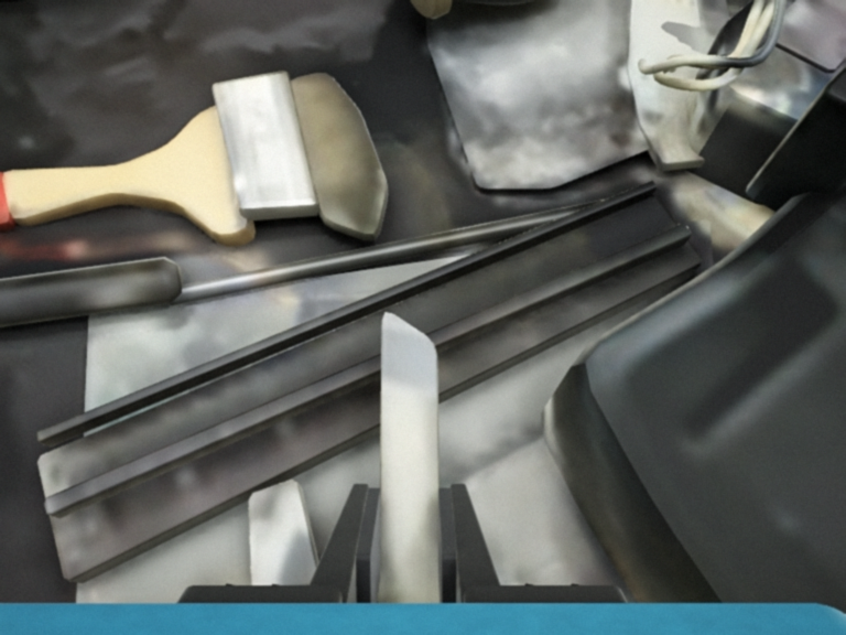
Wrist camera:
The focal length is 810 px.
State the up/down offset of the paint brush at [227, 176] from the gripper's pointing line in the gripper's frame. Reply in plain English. Offset is 0.093 metres up.
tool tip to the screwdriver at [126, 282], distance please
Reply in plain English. It's 0.149 metres.
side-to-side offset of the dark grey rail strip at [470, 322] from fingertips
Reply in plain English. It comes to 0.020 metres to the right.
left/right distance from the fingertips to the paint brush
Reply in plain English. 0.072 metres to the left, more or less.
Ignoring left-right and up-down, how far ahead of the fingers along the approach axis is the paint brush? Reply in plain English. I'd say 0.120 metres.
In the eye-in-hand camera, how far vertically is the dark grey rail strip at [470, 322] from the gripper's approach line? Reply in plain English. Roughly 0.043 metres up.
